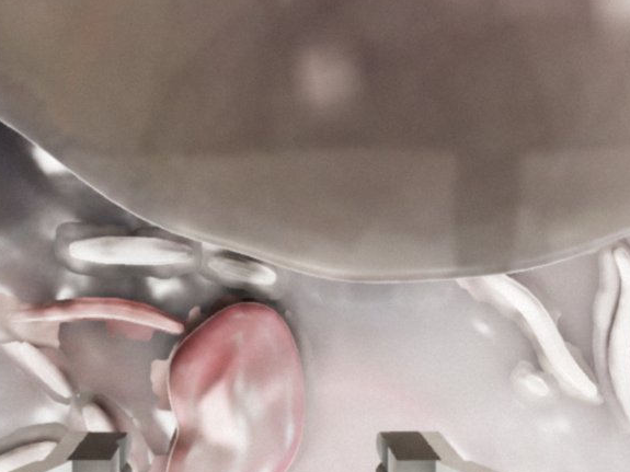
### How far ahead of the fingertips, along the approach axis, is the spot at pixel (251,330)? Tell me briefly.
Looks like 35 millimetres.

### left or right of the jaws: the spot at pixel (533,319)
Tell me briefly.
Right, as far as I can tell.

### Are the gripper fingertips closer than 58 millimetres to the red curved organ? Write 1 for yes and 0 for no.
1

### What up/down adjustment of the end effector, in its own frame, centers it on the spot at pixel (533,319)? Tell me briefly.
26 millimetres up relative to the gripper axis.

### aim check on the spot at pixel (251,330), tolerance 50 millimetres
Write 1 for yes and 0 for no.
1

### Is the gripper going to be short of the spot at pixel (533,319) even after moving 60 millimetres in the direction it points? Write 1 for yes and 0 for no.
0

